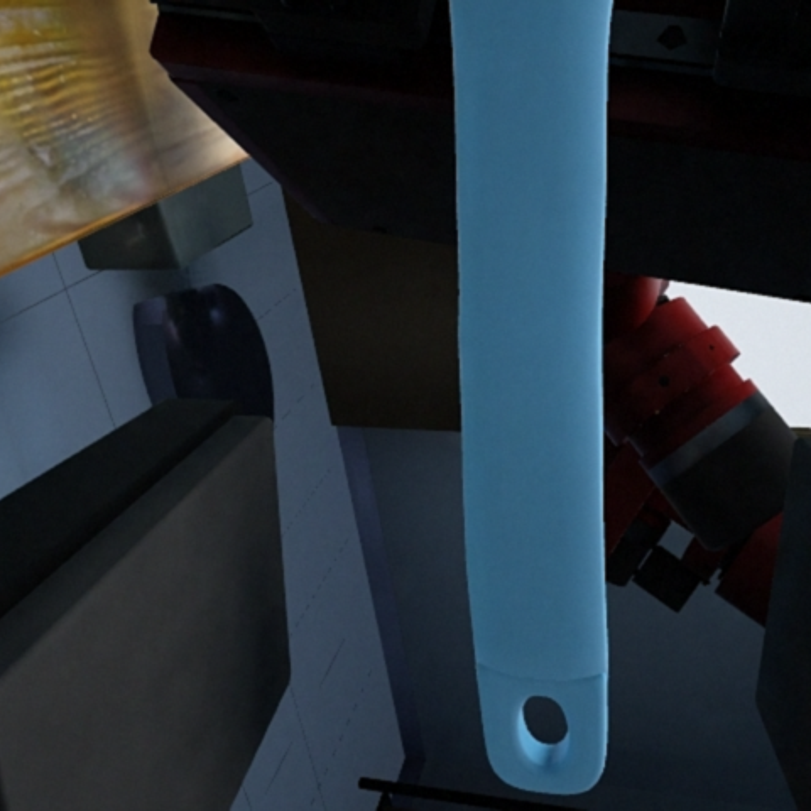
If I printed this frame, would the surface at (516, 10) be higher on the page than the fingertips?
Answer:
Yep.
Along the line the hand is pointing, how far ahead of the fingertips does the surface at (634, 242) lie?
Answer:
Approximately 12.0 centimetres.
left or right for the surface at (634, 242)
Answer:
Should be right.
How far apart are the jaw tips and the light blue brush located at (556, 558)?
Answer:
Approximately 1.4 centimetres.
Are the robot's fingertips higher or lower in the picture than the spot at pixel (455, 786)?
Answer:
In the picture, the robot's fingertips appear higher than the spot at pixel (455, 786).
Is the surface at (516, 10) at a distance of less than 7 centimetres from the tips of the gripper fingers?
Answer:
Yep.
